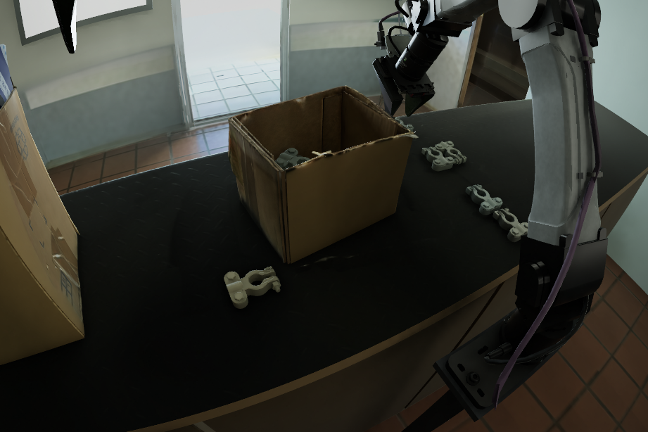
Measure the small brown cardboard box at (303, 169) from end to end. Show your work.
Actual span ≈ 24.8 cm
Edge pixels: (240, 200), (400, 123)
Span in pixels = √((400 − 240)² + (200 − 123)²) = 178 px
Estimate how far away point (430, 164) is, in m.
0.63
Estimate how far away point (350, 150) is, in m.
0.37
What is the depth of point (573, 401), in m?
1.13
